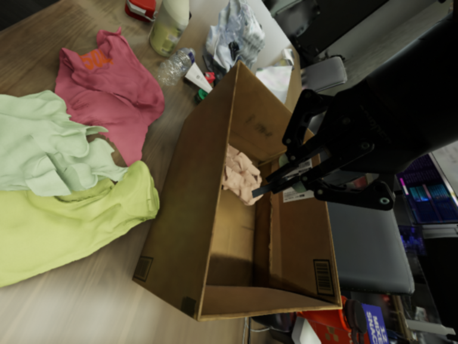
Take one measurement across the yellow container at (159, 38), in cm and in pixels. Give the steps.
Actual span ~ 8.7 cm
Edge pixels: (155, 20), (183, 31)
Span in pixels = sqrt((183 - 155)**2 + (31 - 20)**2) = 30 px
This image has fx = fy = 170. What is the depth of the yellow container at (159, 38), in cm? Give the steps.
Distance = focal length * actual span / span in pixels = 170 * 8.7 / 30 = 49.3 cm
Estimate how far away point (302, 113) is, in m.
0.18
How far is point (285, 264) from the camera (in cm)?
47.9
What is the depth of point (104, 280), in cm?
33.2
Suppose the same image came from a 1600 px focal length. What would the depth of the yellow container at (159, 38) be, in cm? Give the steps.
Distance = focal length * actual span / span in pixels = 1600 * 8.7 / 30 = 464.0 cm
